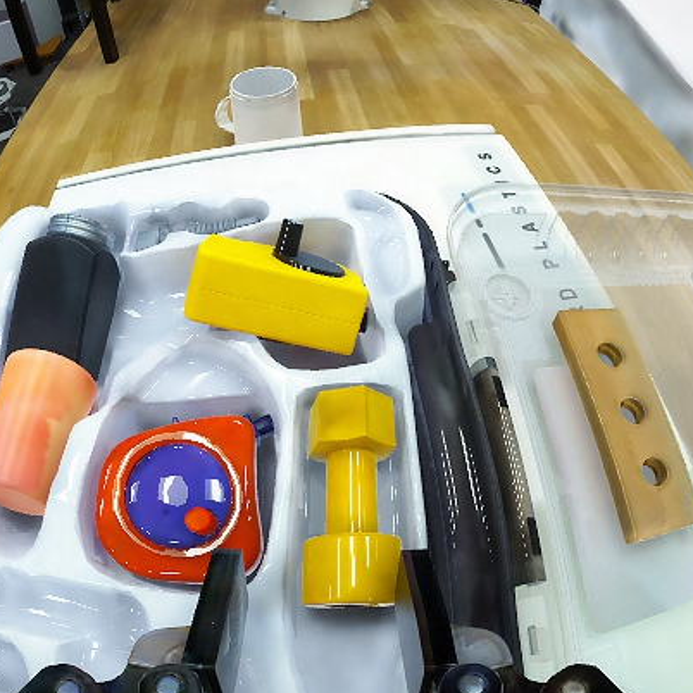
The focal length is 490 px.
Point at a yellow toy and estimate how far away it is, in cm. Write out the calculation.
Position in the image: (231, 283)
Edge pixels: (194, 259), (367, 302)
Size in the image = √((367 - 194)² + (302 - 259)²) = 178 px
Physical size ≈ 6.2 cm
Depth = focal length × physical size / size in the image = 490 × 6.2 / 178 = 17.1 cm
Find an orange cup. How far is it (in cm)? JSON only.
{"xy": [31, 468], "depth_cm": 13.7}
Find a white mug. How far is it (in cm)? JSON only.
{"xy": [269, 92], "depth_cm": 48.3}
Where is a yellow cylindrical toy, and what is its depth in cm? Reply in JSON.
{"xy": [331, 573], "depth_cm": 11.4}
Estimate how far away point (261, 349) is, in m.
0.17
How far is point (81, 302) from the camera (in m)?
0.18
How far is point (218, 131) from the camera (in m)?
0.53
